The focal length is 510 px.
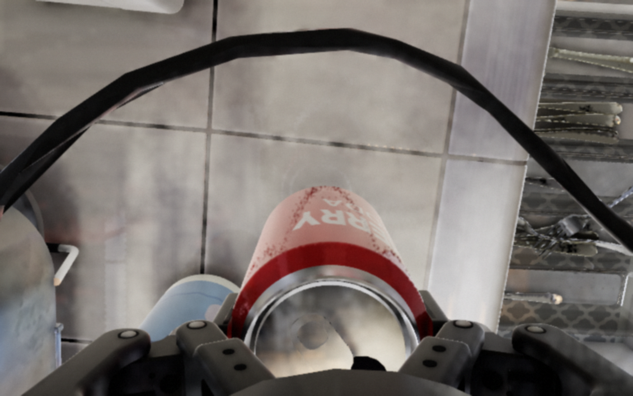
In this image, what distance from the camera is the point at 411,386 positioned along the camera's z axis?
6.5cm

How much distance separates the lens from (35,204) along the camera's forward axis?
293mm

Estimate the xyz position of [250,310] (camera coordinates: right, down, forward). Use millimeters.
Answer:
(-20, 34, 156)

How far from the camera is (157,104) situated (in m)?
0.324

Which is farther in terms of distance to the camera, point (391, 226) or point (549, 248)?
point (549, 248)

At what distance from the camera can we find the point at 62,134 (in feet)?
0.262

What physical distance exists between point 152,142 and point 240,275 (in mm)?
105

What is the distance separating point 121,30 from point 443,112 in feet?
0.677

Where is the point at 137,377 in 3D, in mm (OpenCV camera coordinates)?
(-49, 49, 139)

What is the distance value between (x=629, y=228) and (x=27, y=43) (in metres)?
0.337

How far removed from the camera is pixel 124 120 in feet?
1.070

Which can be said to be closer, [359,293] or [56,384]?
[56,384]

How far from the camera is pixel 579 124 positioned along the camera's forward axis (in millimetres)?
552

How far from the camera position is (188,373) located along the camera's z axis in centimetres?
13.5

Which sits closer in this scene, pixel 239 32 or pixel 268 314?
pixel 268 314

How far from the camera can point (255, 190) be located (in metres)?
0.335

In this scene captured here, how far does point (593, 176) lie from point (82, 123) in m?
0.592
